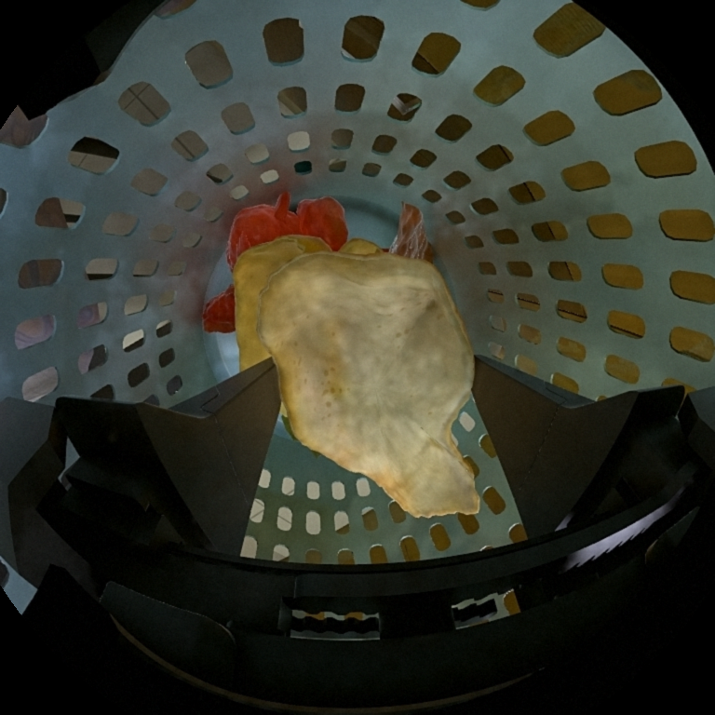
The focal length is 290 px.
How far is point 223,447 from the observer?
0.063m

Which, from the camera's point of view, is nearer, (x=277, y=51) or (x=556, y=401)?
(x=556, y=401)

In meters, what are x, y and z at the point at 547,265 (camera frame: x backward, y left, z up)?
(-0.112, -0.089, 0.043)

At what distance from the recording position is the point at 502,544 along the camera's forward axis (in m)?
0.121

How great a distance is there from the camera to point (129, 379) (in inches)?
9.26

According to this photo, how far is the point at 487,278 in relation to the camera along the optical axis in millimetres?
166

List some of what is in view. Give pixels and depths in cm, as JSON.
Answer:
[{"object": "fruit peel", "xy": [340, 351], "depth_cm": 10.8}, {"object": "light blue basket", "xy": [111, 187], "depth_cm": 5.8}]

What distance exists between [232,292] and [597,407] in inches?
7.69

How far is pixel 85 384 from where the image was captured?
0.278 feet

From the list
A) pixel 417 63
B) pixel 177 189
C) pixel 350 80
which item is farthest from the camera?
pixel 417 63

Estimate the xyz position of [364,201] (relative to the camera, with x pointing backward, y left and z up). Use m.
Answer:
(-0.188, -0.005, 0.111)

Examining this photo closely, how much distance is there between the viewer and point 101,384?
0.312 feet

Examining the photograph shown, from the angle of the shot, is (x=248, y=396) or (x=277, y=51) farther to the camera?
(x=277, y=51)

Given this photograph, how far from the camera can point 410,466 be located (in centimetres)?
12.2

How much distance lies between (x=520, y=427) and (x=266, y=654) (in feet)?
0.279

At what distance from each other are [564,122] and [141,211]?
211 millimetres

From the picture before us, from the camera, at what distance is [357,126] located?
0.092 m

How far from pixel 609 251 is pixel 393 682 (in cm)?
12.6
